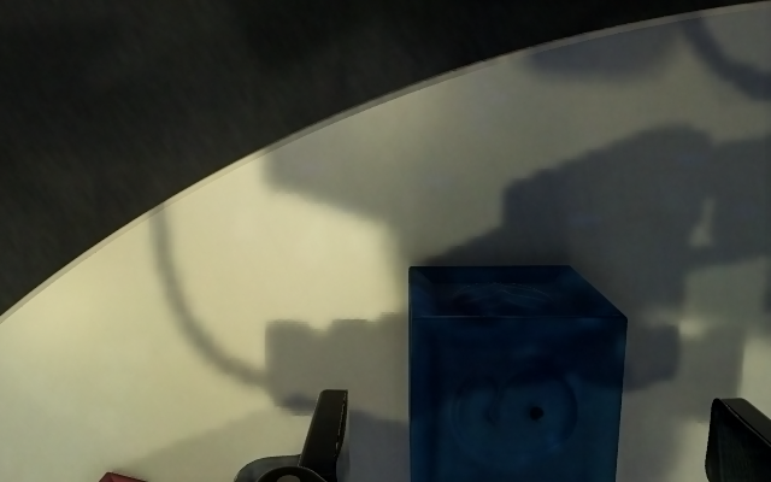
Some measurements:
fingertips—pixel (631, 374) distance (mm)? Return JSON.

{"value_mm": 73}

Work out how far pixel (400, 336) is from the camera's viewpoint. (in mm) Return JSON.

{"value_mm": 216}

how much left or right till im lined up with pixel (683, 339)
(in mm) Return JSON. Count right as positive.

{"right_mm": 66}

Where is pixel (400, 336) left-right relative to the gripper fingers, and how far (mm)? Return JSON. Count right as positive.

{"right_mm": -30}

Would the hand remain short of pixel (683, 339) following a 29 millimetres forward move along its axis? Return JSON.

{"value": true}

